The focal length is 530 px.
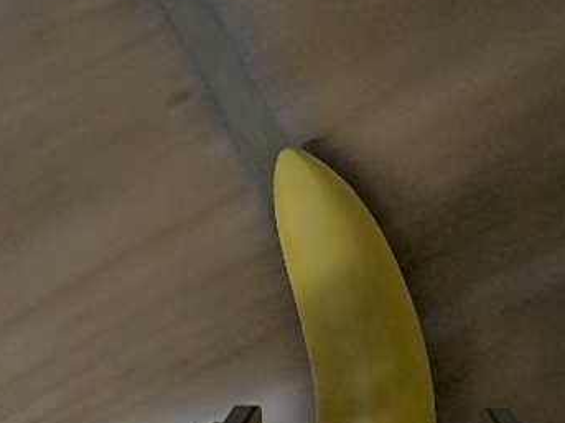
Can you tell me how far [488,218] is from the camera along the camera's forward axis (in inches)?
6.76

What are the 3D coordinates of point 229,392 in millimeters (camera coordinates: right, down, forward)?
(-18, 63, 179)

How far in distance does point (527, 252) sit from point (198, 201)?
112 mm

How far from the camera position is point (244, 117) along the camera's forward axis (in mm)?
189

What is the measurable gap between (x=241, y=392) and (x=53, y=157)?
10.1cm

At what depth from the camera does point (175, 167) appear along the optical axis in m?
0.19

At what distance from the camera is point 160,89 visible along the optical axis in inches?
7.65

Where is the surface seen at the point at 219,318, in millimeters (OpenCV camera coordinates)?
(-21, 38, 182)

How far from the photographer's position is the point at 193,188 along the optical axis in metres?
0.19

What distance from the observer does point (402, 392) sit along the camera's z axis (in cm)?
14.0

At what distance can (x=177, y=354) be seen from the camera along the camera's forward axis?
18.3 cm

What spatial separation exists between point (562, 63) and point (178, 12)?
12.6 cm

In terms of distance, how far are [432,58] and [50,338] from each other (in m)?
0.16

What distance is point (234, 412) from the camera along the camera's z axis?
0.14 m
